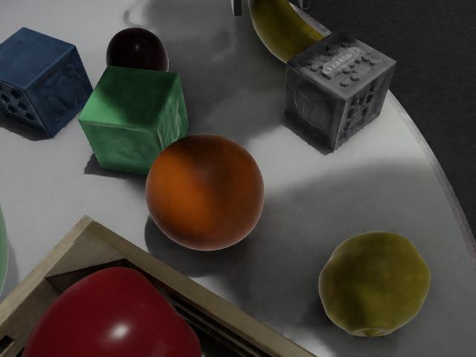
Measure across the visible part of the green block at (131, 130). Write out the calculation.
Physical size ≈ 7.4 cm
Edges: (127, 171), (138, 69)
Size in the image = sqrt((138 - 127)^2 + (171 - 69)^2) = 103 px
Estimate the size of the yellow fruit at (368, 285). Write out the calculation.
Physical size ≈ 5.7 cm
Edges: (325, 313), (419, 254)
Size in the image = sqrt((419 - 325)^2 + (313 - 254)^2) = 111 px
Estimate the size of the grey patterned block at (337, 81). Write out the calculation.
Physical size ≈ 7.6 cm
Edges: (302, 128), (367, 44)
Size in the image = sqrt((367 - 302)^2 + (128 - 44)^2) = 106 px
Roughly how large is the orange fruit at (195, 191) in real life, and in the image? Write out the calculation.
Physical size ≈ 6.8 cm
Edges: (145, 191), (264, 191)
Size in the image = 264 - 145 = 119 px
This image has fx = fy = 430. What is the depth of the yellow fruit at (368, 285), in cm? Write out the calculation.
Distance = focal length * physical size / size in the image = 430 * 5.7 / 111 = 22.1 cm
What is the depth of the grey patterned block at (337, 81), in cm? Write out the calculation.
Distance = focal length * physical size / size in the image = 430 * 7.6 / 106 = 30.8 cm
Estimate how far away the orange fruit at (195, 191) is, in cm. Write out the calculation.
Distance = focal length * physical size / size in the image = 430 * 6.8 / 119 = 24.6 cm
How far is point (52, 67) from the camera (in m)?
0.313
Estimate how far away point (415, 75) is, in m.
1.923
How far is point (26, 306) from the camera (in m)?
0.212
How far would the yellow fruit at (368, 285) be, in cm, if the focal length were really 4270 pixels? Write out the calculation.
Distance = focal length * physical size / size in the image = 4270 * 5.7 / 111 = 219.3 cm
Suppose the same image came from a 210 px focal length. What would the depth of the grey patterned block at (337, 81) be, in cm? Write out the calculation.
Distance = focal length * physical size / size in the image = 210 * 7.6 / 106 = 15.1 cm
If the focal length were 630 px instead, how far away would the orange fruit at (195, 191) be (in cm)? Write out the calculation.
Distance = focal length * physical size / size in the image = 630 * 6.8 / 119 = 36.0 cm
